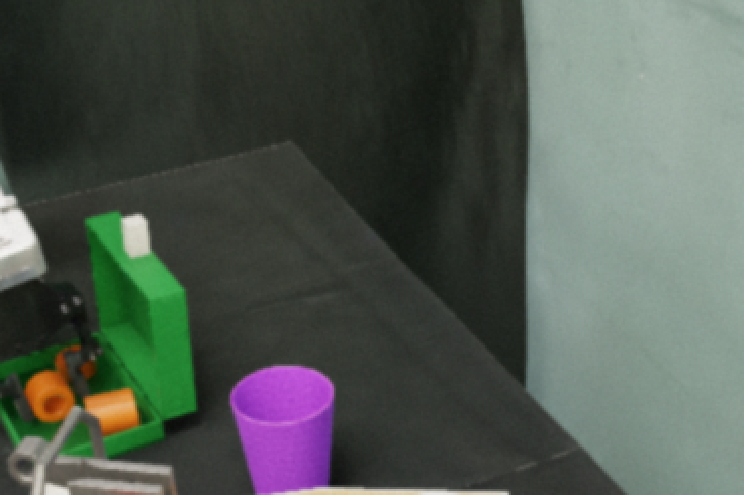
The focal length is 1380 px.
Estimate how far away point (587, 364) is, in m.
1.490
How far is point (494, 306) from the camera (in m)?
1.544
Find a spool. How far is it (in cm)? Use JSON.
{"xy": [61, 399], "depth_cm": 98.0}
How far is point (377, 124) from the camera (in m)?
1.486
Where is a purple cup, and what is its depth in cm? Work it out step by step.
Location: (271, 441)
Opposite edges: (240, 435), (331, 422)
Apparent span = √((331 − 240)² + (435 − 422)²) = 92 px
True span ≈ 5.5 cm
Distance = focal length × true span / apparent span = 1380 × 5.5 / 92 = 82.5 cm
